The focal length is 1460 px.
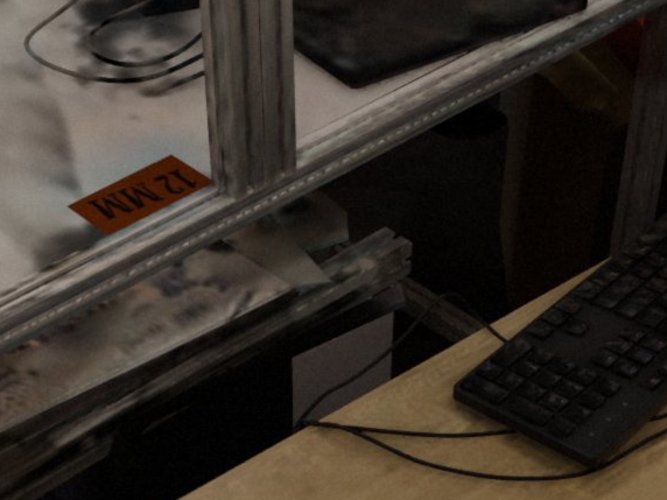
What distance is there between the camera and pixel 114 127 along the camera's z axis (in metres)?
1.446

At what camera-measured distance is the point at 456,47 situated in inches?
60.58

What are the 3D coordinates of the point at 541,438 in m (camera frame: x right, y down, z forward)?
(0.148, 0.135, 1.055)

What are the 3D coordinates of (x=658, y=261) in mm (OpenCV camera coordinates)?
(261, 11, 1213)

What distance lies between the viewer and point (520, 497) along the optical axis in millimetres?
1027

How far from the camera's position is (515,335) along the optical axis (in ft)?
3.759

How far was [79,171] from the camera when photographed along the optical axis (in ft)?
4.539

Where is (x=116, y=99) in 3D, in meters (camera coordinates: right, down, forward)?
(-0.221, -0.153, 1.489)

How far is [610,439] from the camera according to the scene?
1.045 metres

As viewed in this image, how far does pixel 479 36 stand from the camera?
1551mm

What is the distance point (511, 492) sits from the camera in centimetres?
103.0

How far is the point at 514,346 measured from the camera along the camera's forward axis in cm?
112.9
